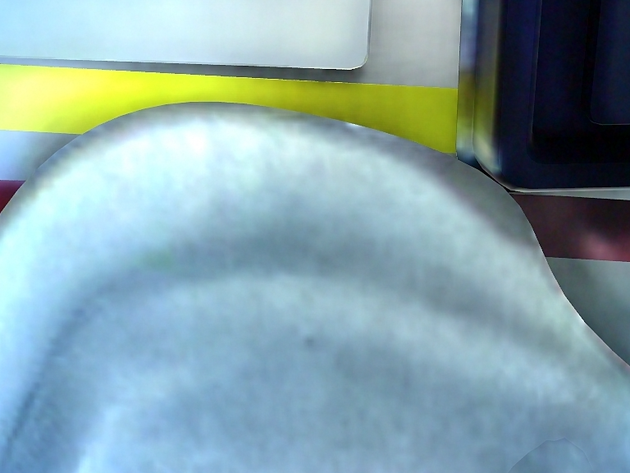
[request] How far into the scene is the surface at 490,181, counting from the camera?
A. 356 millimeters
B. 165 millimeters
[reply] B
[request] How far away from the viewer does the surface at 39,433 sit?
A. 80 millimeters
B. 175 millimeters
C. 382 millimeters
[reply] B
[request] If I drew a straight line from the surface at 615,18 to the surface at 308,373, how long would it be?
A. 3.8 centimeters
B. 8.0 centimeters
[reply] B
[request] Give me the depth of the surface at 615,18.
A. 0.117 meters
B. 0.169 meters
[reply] B
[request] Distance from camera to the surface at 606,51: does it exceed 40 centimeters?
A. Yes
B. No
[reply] B
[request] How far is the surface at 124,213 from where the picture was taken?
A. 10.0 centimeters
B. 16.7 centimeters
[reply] B
